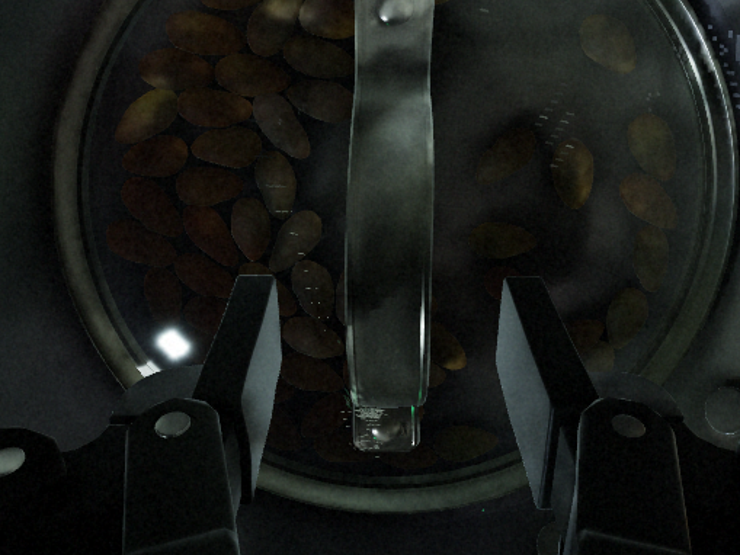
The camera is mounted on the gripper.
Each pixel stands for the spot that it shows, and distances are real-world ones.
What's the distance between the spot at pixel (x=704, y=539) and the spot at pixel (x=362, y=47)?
Between the spot at pixel (x=704, y=539) and the spot at pixel (x=362, y=47), the distance is 10.6 cm.
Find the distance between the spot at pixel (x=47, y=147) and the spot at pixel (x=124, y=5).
Measured point to point, the spot at pixel (x=47, y=147) and the spot at pixel (x=124, y=5) are 3.9 cm apart.
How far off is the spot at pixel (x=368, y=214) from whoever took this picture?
The camera sees the spot at pixel (x=368, y=214) at a depth of 12.1 cm.
